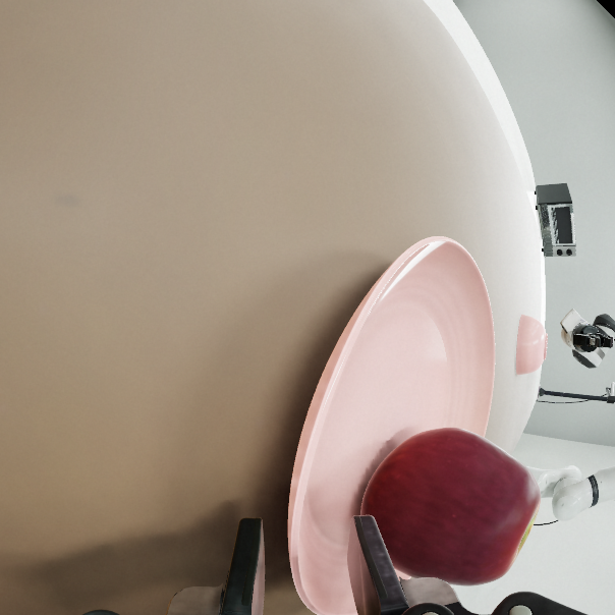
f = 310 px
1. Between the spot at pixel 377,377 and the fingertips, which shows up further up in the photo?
The spot at pixel 377,377
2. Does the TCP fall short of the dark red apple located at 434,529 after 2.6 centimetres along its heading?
Nope
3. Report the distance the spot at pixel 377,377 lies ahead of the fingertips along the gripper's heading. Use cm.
5.8
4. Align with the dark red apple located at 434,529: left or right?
right
